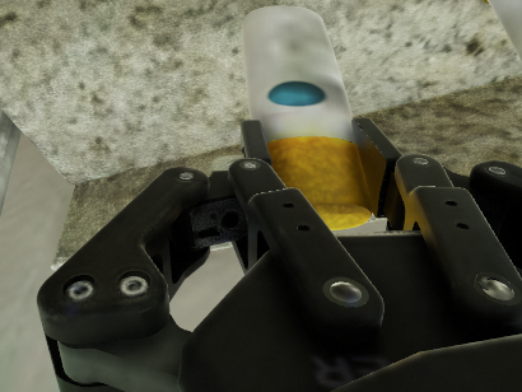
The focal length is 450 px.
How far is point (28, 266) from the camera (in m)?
0.355
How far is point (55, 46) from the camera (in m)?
0.283
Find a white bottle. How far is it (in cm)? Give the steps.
Position in the image: (290, 40)
Edges: (246, 82), (339, 72)
Span in the image = √((339 - 246)² + (82 - 72)²) = 94 px
Physical span ≈ 3.9 cm
Depth = focal length · physical span / span in the image = 450 · 3.9 / 94 = 18.7 cm
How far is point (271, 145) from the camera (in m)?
0.159
